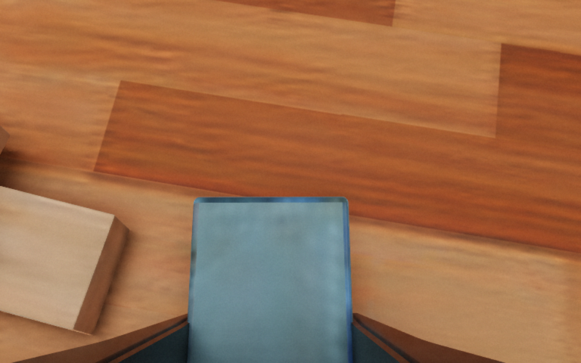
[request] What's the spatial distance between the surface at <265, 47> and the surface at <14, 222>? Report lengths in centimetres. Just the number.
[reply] 8.1
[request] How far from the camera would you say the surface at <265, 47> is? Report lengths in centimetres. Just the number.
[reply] 17.0
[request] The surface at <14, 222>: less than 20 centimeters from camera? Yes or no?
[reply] yes
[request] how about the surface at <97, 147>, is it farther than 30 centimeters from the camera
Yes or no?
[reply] no
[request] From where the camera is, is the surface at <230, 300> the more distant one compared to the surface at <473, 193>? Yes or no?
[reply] no
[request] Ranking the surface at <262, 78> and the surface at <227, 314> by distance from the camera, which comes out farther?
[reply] surface at <262, 78>
